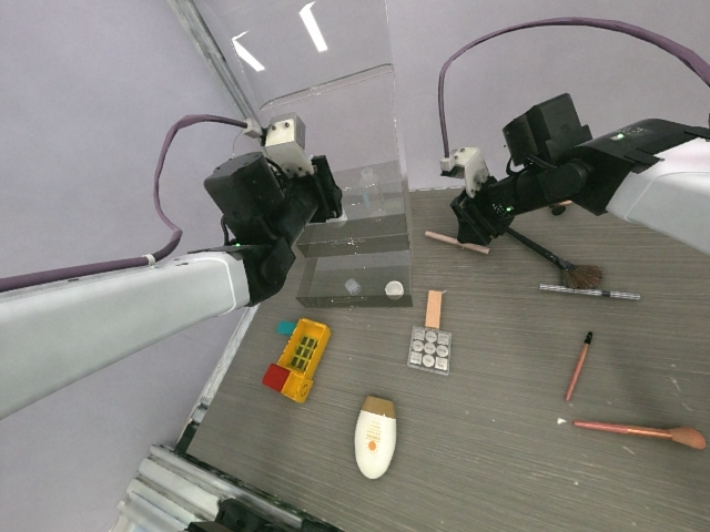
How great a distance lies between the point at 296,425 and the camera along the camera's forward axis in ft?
1.302

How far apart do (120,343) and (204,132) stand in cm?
56.1

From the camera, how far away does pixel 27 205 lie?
0.305m

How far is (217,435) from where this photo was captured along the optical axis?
423 millimetres

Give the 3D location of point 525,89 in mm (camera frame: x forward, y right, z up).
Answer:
(454, 337, 351)

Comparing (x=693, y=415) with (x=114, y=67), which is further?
(x=114, y=67)

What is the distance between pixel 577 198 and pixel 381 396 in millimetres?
377

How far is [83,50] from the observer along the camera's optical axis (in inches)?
13.68

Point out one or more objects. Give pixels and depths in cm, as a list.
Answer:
- fan makeup brush (581, 275): 39.8 cm
- white sun cream bottle (379, 442): 33.3 cm
- wooden block (434, 317): 42.3 cm

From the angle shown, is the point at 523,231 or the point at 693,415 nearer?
the point at 693,415

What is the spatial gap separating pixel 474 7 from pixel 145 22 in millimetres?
582

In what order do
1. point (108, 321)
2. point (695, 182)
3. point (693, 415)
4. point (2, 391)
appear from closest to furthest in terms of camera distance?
1. point (2, 391)
2. point (108, 321)
3. point (695, 182)
4. point (693, 415)

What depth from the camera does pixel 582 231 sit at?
45.5 centimetres

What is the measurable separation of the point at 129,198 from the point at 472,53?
2.226ft

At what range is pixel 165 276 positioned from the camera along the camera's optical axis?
163 mm

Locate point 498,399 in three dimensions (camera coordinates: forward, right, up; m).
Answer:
(0.342, 0.215, -0.200)

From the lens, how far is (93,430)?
371mm

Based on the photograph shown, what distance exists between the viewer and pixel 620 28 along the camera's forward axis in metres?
0.251
